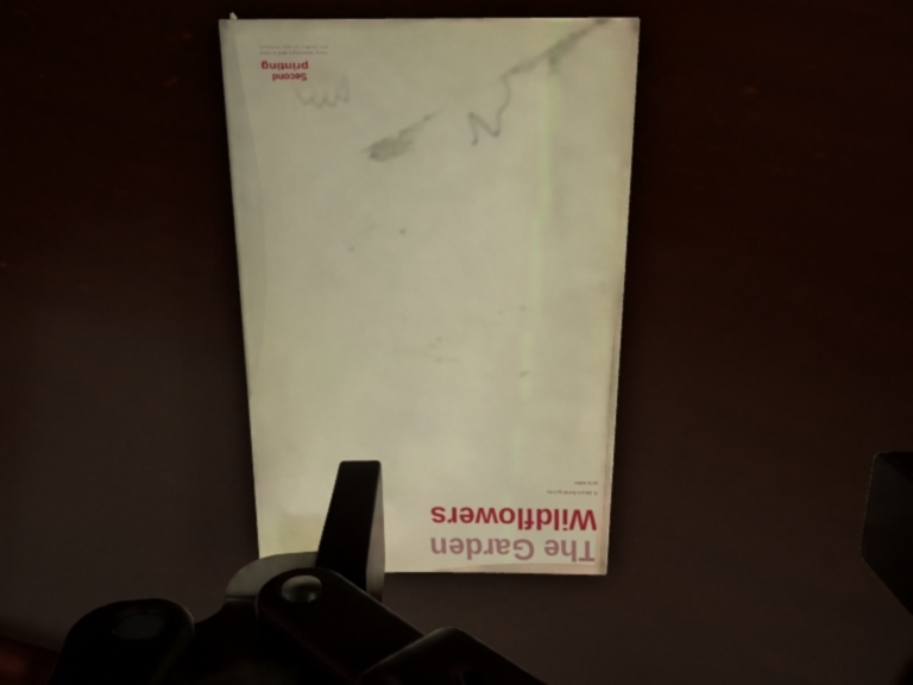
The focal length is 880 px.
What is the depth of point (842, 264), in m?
0.283
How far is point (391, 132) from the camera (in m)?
0.269
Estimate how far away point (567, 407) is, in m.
0.295
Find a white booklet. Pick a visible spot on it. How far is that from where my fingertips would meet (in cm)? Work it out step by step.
Where the fingertips would meet: at (609, 470), depth ≈ 16.9 cm
White booklet: at (433, 341), depth ≈ 28.9 cm
Forward = object depth - fingertip depth = 28.9 - 16.9 = 12.0 cm
Right of the fingertips ≈ -3.7 cm
Down from the fingertips ≈ -2.5 cm
Straight-line distance = √(forward² + right² + down²) = √(12.0² + (-3.7)² + (-2.5)²) = 12.8 cm
